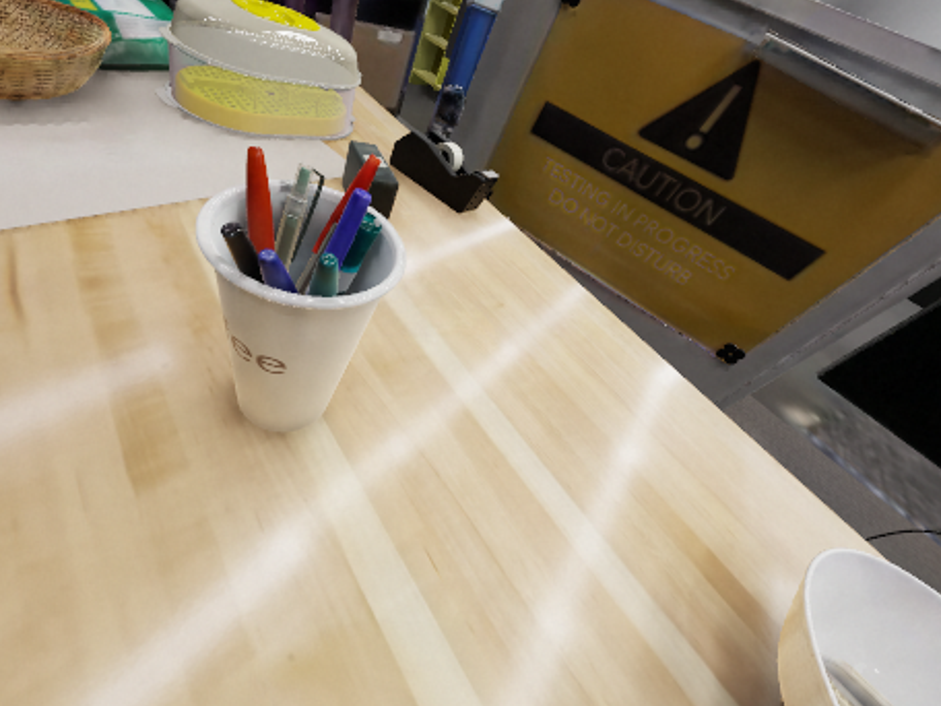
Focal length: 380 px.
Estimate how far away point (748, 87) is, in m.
0.830
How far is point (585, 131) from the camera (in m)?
1.048
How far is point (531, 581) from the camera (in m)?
0.233
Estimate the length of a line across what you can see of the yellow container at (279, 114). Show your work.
Physical size ≈ 6.8 cm
Edges: (247, 136), (261, 78)
Size in the image = √((261 - 247)² + (136 - 78)²) = 60 px
